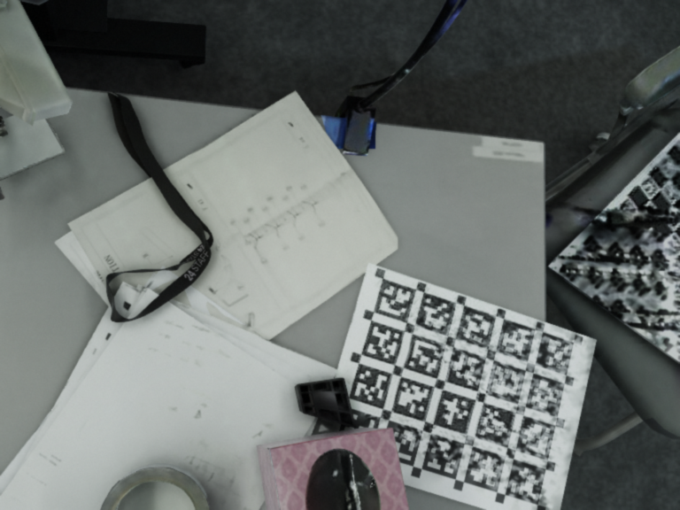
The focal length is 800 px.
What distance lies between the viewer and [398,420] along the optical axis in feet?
2.791

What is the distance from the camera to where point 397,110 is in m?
1.734

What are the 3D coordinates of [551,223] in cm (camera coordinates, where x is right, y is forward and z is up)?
(32.1, 121.8, 4.8)

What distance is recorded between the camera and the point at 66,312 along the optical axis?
2.646 ft

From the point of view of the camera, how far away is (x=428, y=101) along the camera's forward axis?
1.752 meters

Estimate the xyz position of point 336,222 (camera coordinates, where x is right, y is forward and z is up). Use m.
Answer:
(-0.004, 0.878, 0.035)

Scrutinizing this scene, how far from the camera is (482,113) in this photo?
1.773 m

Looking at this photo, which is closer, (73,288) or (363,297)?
(73,288)

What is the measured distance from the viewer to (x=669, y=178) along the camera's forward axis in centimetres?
125.0

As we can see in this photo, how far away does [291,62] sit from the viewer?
1706mm

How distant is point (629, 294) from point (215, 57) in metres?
0.965

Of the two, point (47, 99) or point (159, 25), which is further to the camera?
point (159, 25)

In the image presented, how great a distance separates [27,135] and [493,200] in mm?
507

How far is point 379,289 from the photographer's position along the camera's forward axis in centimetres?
87.4

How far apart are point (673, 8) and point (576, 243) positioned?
1.035 metres

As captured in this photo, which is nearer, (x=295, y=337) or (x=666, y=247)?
(x=295, y=337)

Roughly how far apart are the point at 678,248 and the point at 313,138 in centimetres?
65.7
